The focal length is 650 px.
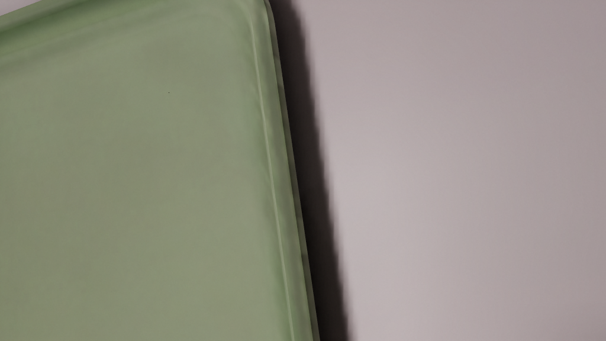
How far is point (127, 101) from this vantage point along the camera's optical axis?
0.751ft

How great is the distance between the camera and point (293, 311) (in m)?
0.179

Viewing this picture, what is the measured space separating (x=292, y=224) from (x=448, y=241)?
1.73 inches

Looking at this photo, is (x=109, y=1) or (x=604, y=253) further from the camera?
(x=109, y=1)

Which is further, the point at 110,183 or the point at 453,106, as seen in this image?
the point at 110,183

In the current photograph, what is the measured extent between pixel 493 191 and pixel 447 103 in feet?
0.095

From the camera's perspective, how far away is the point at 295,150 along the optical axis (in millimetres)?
205

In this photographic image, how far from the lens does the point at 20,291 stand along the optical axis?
0.232 meters

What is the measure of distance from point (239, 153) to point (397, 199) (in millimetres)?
53

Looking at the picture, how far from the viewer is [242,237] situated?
20.4 cm

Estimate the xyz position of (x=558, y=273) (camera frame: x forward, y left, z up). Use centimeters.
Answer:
(17.1, -6.7, -2.7)

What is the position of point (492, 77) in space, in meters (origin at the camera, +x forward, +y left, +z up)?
(0.186, -0.054, 0.026)

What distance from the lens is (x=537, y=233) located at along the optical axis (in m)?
0.175

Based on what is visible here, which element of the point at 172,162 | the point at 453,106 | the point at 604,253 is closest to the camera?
the point at 604,253

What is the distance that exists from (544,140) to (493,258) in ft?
0.115

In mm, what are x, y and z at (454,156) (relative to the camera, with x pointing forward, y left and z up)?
(186, -43, 4)

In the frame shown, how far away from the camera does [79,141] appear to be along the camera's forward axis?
23.4 centimetres

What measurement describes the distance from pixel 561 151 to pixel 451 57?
41 mm

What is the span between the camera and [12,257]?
23.6 cm

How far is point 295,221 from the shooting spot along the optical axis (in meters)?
0.183

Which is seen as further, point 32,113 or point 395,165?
point 32,113

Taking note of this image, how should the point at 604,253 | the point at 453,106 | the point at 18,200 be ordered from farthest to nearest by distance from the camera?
1. the point at 18,200
2. the point at 453,106
3. the point at 604,253
